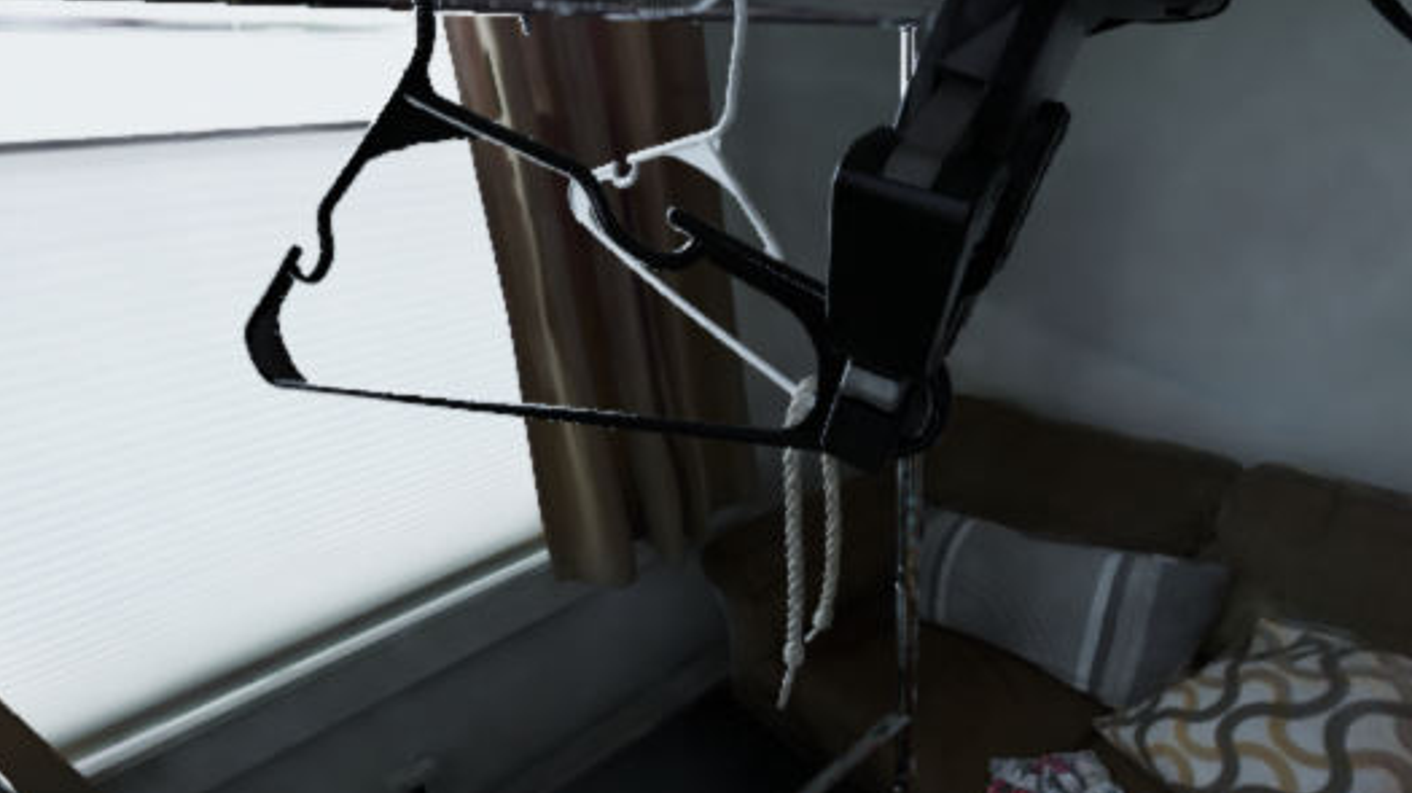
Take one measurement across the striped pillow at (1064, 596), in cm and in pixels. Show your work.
Actual size ~ 29.1 cm
Endpoints: (1050, 671), (1076, 540)
Size in pixels = sqrt((1076 - 1050)**2 + (671 - 540)**2) = 134 px
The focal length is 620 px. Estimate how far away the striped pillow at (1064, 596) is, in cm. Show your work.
Depth = focal length * actual size / size in pixels = 620 * 29.1 / 134 = 134.6 cm
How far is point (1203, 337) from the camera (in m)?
1.527
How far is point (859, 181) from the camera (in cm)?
11.5
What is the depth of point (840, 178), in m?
0.116
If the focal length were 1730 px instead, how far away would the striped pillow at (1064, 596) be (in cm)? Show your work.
Depth = focal length * actual size / size in pixels = 1730 * 29.1 / 134 = 375.7 cm
